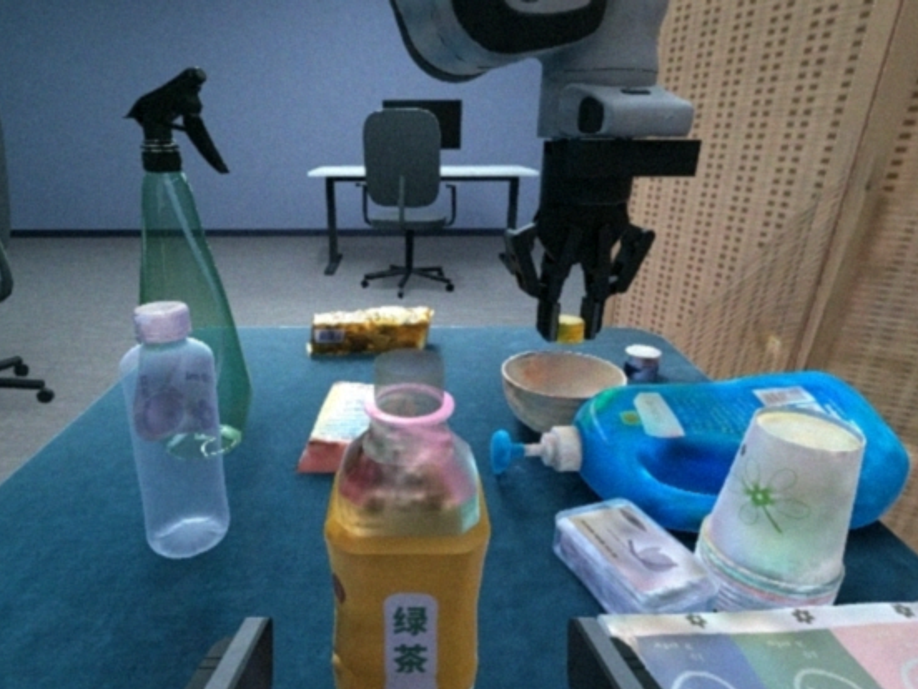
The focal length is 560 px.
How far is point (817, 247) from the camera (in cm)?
85.0
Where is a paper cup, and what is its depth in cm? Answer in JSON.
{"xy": [804, 478], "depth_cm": 29.8}
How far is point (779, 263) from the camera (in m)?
0.918
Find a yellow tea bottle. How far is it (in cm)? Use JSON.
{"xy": [384, 598], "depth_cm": 20.3}
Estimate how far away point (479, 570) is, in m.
0.207
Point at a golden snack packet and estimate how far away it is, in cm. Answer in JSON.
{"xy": [350, 338], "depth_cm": 72.9}
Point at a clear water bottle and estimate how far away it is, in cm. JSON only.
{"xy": [183, 378], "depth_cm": 33.9}
